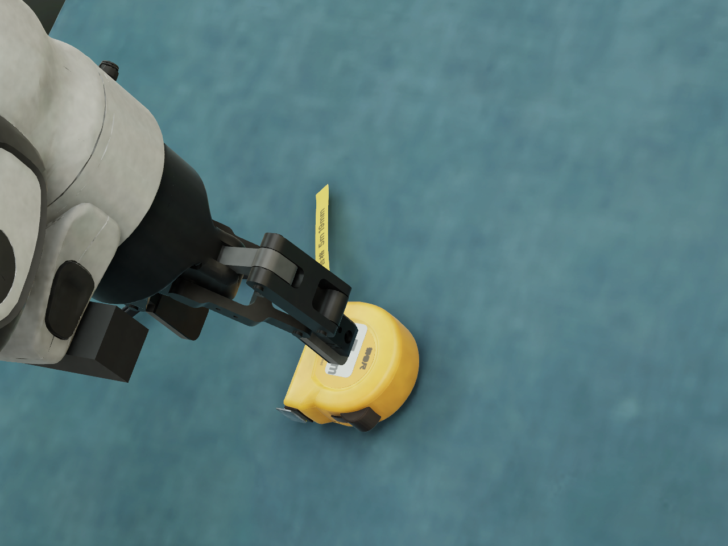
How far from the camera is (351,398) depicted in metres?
1.19

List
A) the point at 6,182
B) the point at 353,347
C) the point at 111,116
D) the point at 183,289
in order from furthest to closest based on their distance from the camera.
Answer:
the point at 353,347
the point at 183,289
the point at 111,116
the point at 6,182

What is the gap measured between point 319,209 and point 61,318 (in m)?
0.35

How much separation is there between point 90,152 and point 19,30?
0.06m

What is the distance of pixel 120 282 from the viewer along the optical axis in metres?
1.00

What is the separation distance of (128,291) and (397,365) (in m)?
0.22

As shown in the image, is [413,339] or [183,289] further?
[413,339]

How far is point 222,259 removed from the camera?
3.380 feet

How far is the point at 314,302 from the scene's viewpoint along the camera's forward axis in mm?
1053

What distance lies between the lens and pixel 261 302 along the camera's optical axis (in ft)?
3.46

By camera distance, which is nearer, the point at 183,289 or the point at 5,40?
the point at 5,40

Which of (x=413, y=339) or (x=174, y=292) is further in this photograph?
(x=413, y=339)

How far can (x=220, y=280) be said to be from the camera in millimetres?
1031

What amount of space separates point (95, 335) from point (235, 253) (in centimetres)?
9.2

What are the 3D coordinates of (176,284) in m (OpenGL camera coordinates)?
(-0.086, -0.005, -1.045)

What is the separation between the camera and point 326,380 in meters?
1.20

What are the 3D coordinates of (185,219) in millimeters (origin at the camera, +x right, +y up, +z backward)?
(-79, 23, -1006)

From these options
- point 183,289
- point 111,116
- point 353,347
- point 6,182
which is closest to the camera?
point 6,182

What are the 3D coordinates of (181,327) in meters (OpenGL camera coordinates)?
(-0.091, -0.027, -1.140)

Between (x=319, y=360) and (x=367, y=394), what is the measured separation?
0.04m

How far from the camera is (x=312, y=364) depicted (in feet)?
3.96

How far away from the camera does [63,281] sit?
954 mm

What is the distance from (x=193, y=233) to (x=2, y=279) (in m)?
0.15
